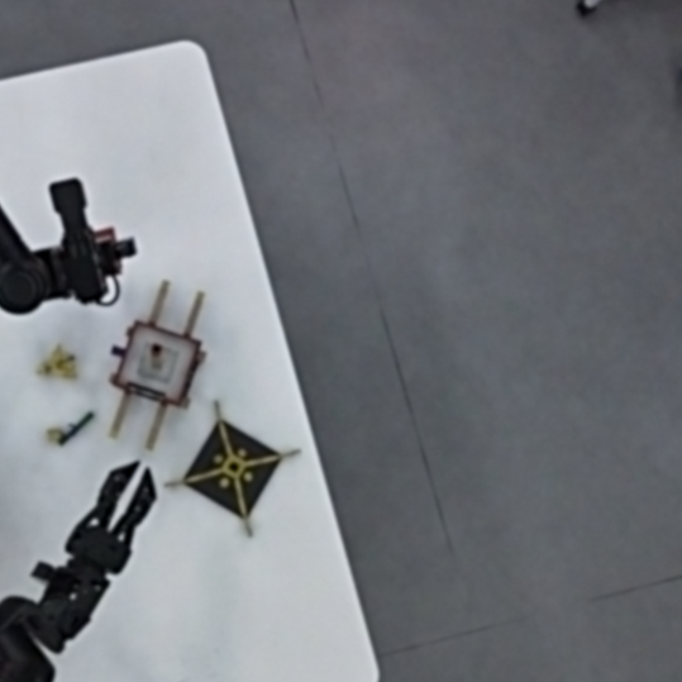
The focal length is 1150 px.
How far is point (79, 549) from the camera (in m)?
1.660
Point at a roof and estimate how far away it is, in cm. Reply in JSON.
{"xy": [208, 478], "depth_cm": 193.8}
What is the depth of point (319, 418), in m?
2.801
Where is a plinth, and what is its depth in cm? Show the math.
Position in the image: (168, 390)
Endpoints: (145, 398), (168, 330)
Size in pixels = sqrt((168 - 145)^2 + (398 - 330)^2) = 72 px
True size ≈ 11.8 cm
Depth = focal length * true size / size in pixels = 1150 * 11.8 / 72 = 188.5 cm
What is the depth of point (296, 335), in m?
2.837
